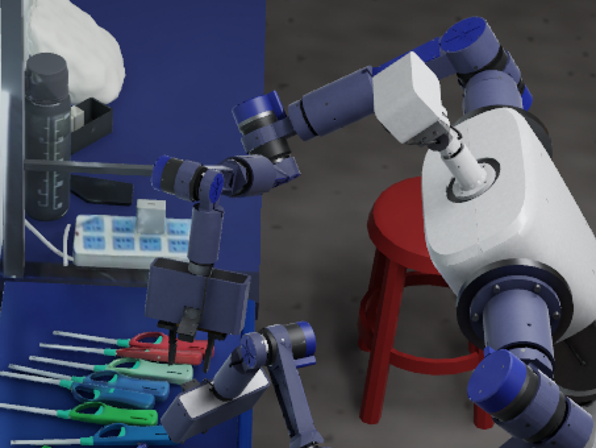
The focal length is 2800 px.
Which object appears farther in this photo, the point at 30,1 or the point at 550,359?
the point at 30,1

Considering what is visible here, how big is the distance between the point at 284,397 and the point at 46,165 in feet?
2.67

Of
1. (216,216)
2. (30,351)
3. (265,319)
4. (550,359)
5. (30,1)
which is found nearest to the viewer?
(550,359)

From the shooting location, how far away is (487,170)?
407.8 cm

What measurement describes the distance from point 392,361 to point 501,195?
1.62m

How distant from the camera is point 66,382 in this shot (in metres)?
4.54

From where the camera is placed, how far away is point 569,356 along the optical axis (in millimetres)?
4185

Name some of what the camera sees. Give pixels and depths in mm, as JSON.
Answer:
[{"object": "red lighter", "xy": [162, 344], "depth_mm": 4631}, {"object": "green lighter", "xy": [124, 417], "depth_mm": 4478}, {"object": "dark water bottle lid", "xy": [48, 91], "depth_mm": 4777}, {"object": "blue lighter", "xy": [148, 388], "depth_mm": 4537}]

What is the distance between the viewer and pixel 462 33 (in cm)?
440.7

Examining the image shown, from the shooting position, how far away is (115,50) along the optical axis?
5.28 metres

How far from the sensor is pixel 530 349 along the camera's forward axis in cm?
384.3

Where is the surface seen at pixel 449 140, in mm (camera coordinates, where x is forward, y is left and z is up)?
(3998, -216, 119)

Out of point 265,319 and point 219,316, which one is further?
point 265,319

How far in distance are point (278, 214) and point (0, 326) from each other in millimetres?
1645

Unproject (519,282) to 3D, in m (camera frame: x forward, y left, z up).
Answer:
(3.933, -0.310, -0.082)

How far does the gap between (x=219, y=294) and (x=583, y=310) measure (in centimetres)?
55.4

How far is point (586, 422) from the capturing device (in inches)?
150.44

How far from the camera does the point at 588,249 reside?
13.591ft
